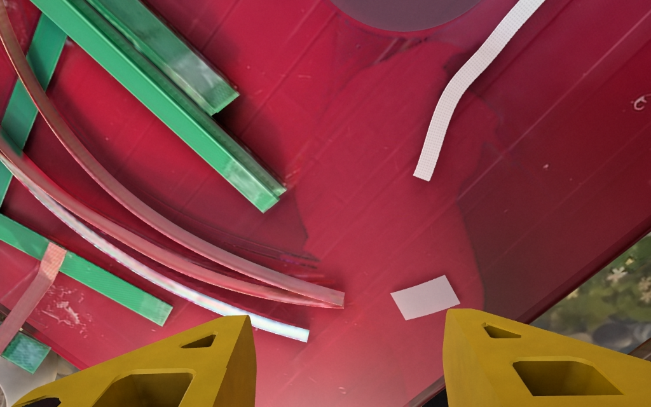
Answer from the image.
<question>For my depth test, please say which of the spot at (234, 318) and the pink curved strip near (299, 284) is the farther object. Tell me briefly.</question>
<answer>Probably the pink curved strip near (299, 284).</answer>
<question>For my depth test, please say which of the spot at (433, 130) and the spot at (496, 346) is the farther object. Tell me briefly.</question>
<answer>Probably the spot at (433, 130).</answer>
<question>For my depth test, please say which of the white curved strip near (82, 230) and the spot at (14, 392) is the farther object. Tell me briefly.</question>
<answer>Probably the spot at (14, 392).</answer>
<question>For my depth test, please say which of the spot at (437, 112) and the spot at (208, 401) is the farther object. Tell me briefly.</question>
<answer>Probably the spot at (437, 112).</answer>
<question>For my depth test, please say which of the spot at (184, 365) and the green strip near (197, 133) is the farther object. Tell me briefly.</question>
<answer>Probably the green strip near (197, 133).</answer>
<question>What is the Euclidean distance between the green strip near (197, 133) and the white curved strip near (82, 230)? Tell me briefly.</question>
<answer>Estimated: 91 mm.</answer>
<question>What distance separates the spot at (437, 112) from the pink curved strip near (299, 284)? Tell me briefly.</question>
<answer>Best guess: 120 mm.</answer>
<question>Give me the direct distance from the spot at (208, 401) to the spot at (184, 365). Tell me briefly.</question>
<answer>11 mm</answer>
